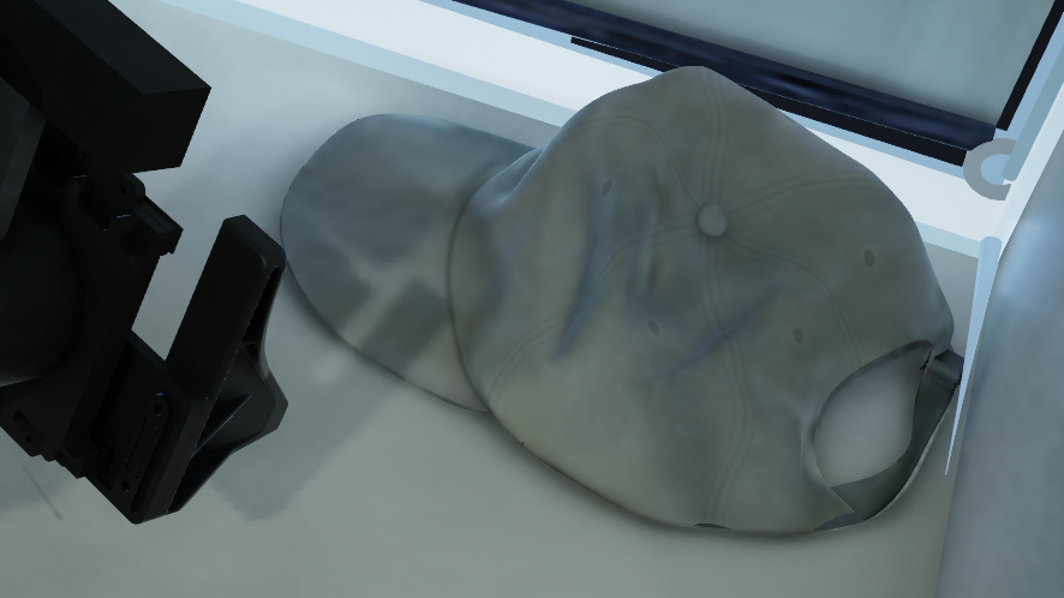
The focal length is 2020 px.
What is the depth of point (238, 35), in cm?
93.5
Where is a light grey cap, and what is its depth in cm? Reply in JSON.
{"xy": [722, 350], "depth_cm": 76.6}
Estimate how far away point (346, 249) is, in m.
0.819
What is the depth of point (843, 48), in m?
0.897
